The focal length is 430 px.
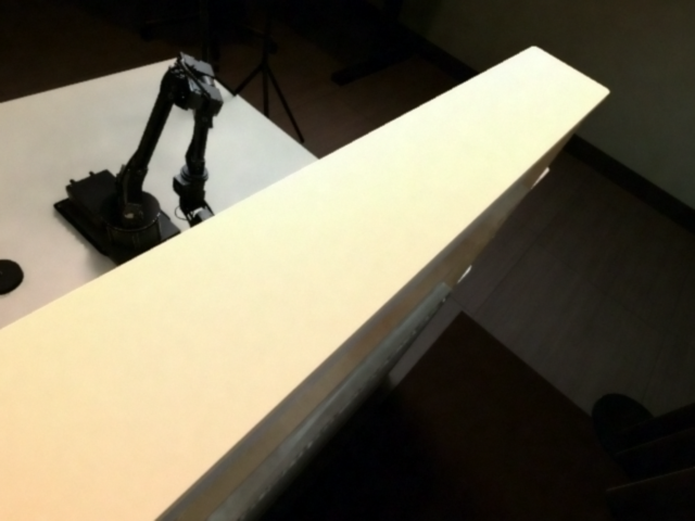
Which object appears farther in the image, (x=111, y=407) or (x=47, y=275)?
(x=47, y=275)

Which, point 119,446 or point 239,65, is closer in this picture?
point 119,446

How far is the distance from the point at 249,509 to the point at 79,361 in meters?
0.425

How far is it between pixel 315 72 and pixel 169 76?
69.62 inches

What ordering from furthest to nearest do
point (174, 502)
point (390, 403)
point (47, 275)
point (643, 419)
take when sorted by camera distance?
point (643, 419) → point (390, 403) → point (47, 275) → point (174, 502)

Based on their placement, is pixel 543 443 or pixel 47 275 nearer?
pixel 47 275

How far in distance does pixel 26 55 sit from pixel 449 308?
1.977 m

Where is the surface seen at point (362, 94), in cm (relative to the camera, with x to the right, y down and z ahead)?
(7.5, -84.9, 221.3)

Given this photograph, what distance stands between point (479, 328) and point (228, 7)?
6.549 feet

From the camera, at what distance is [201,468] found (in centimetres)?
19.6

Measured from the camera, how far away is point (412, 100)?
2299 mm

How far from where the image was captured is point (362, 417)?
3.952 feet

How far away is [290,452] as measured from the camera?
1.919ft

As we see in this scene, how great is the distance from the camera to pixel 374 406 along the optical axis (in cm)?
123.2

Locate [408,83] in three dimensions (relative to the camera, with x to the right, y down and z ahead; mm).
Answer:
(341, -988, 2403)

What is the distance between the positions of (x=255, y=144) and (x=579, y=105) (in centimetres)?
80.0

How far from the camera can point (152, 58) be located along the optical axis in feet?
6.481

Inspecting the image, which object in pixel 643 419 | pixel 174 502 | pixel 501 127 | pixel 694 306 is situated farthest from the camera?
pixel 694 306

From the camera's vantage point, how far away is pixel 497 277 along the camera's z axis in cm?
165.9

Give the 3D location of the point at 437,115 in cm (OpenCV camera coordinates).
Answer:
(8.9, -14.4, 42.9)

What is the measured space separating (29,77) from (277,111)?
0.972 m

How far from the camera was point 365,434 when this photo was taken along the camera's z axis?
3.844 ft

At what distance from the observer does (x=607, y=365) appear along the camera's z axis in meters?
1.527
